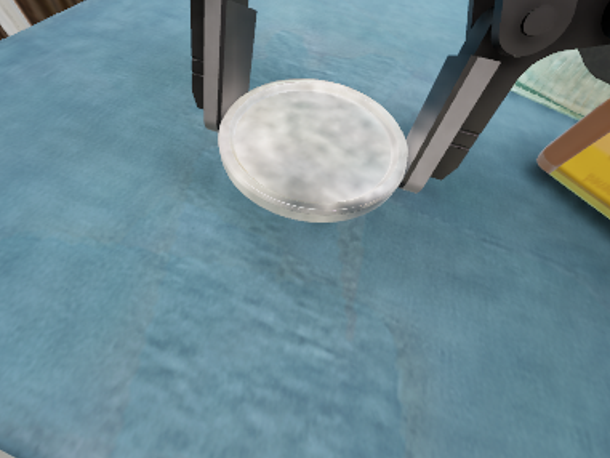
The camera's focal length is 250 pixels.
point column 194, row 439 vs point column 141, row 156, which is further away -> point column 141, row 156
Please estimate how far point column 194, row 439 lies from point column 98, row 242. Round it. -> 9 cm
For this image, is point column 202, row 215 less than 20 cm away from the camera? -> yes
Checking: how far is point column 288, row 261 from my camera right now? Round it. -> 12 cm
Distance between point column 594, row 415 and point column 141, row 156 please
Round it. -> 24 cm
